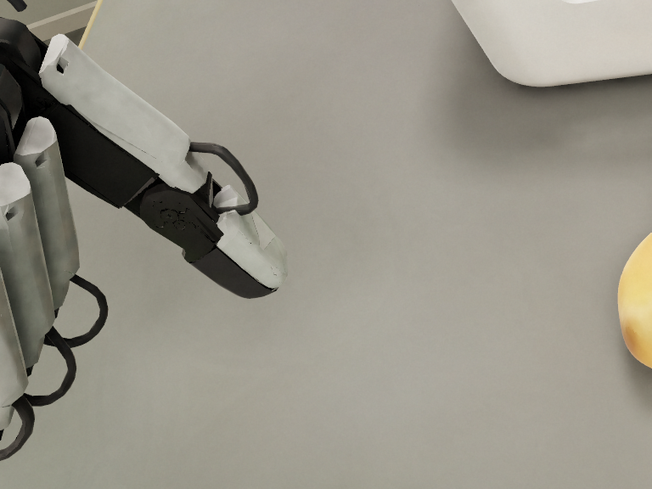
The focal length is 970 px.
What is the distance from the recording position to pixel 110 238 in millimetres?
547

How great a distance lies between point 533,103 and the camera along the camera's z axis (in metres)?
0.461

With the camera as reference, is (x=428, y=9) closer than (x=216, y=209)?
No

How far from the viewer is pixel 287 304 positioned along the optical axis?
1.479 feet

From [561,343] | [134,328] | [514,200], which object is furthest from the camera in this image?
[134,328]

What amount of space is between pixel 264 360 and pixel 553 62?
0.189m

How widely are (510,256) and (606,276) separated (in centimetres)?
4.3

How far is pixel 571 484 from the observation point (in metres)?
0.334

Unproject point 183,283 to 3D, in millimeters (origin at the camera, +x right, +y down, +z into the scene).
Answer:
(-72, 20, 494)

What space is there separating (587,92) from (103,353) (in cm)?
26.8

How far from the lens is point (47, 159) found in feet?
0.724

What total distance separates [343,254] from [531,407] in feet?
0.425

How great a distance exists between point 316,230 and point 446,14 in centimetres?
15.4

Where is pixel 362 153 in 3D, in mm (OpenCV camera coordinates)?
(19, -47, 495)

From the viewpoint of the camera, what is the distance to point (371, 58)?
543 millimetres

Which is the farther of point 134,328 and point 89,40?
point 89,40

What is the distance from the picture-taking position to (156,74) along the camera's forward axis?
0.641m

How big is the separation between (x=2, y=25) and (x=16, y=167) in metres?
0.041

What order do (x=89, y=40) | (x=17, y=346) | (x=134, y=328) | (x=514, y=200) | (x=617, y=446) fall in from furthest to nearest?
(x=89, y=40) → (x=134, y=328) → (x=514, y=200) → (x=617, y=446) → (x=17, y=346)

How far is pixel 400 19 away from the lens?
1.819 ft

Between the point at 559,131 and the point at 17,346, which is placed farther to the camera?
the point at 559,131

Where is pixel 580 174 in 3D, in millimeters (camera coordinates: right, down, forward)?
(110, -30, 420)

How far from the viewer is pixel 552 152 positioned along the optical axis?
43.6cm
